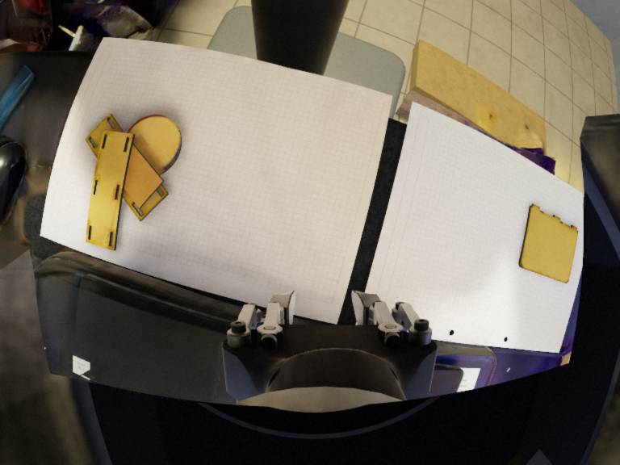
Seen from the camera, the notched tan panel at (540, 238) lies at a depth of 28.1 cm.
The vector from the white sheet at (446, 243) to the notched tan panel at (540, 238) has a length of 13.1 cm.
Comparing how far the white sheet at (446, 243) and the round wooden disc at (152, 141) are from the camera, the nearer is the round wooden disc.
